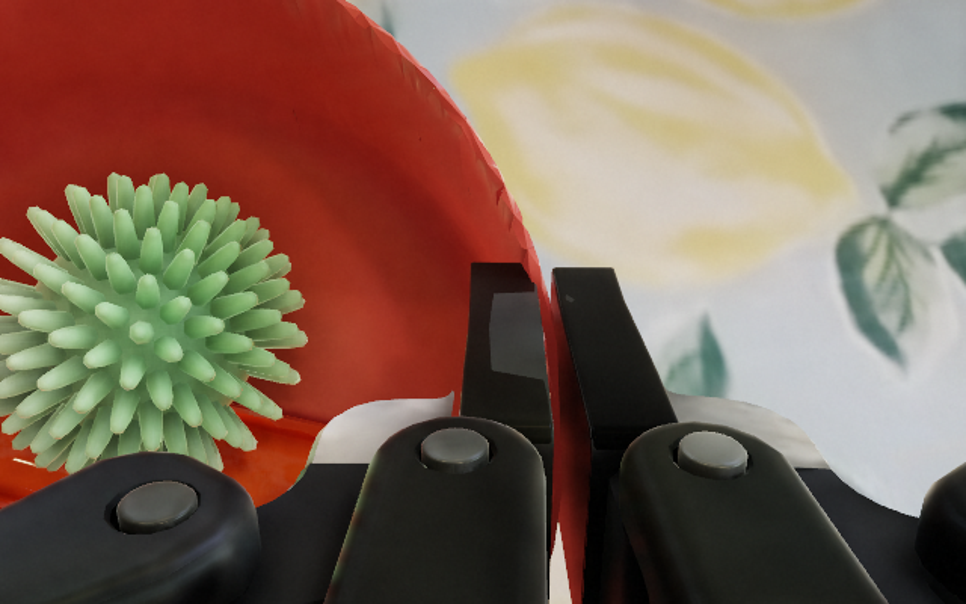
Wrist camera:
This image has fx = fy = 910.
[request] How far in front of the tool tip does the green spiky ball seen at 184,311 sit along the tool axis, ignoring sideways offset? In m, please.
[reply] 0.005 m
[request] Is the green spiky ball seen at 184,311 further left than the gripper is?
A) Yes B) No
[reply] A)
